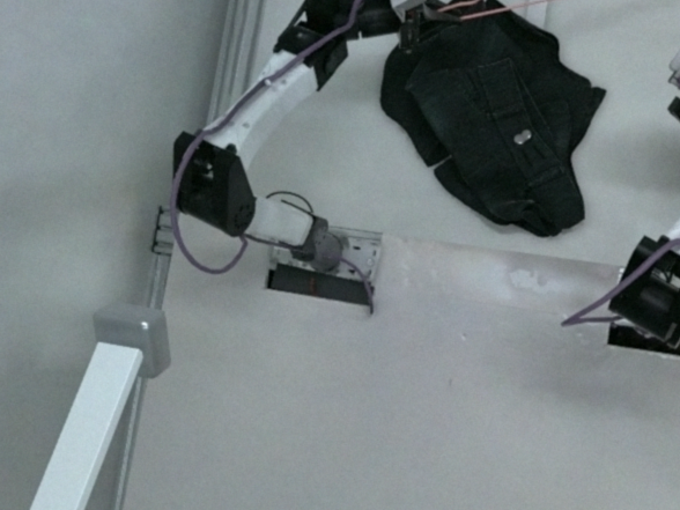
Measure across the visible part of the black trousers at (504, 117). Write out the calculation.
Physical size ≈ 28.4 cm
Edges: (438, 180), (563, 63)
Size in the image = √((563 − 438)² + (180 − 63)²) = 171 px
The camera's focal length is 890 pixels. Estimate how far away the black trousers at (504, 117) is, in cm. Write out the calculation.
Depth = focal length × physical size ÷ size in the image = 890 × 28.4 ÷ 171 = 147.8 cm
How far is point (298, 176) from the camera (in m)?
1.606
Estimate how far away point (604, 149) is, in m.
1.468
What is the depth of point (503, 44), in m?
1.502
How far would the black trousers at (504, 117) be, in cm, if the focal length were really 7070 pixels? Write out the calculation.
Depth = focal length × physical size ÷ size in the image = 7070 × 28.4 ÷ 171 = 1174.2 cm
